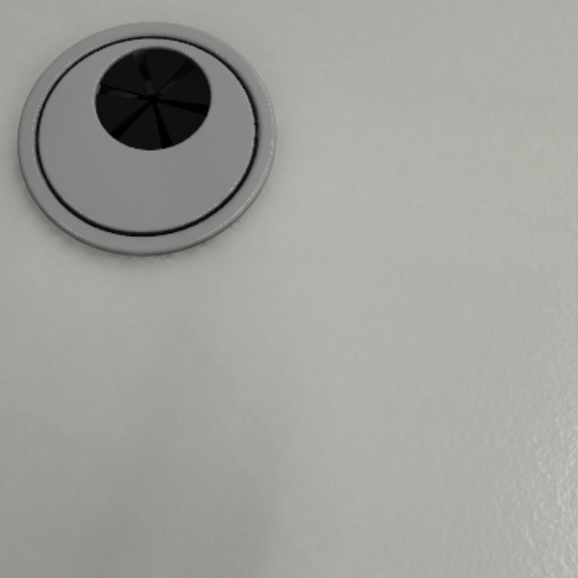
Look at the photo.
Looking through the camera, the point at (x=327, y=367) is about 22 cm away.
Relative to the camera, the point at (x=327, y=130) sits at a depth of 24 cm.
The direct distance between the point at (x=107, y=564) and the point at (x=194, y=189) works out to 8 cm.
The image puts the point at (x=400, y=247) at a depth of 23 cm.
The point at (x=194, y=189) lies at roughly 23 cm from the camera.
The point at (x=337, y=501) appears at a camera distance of 21 cm.
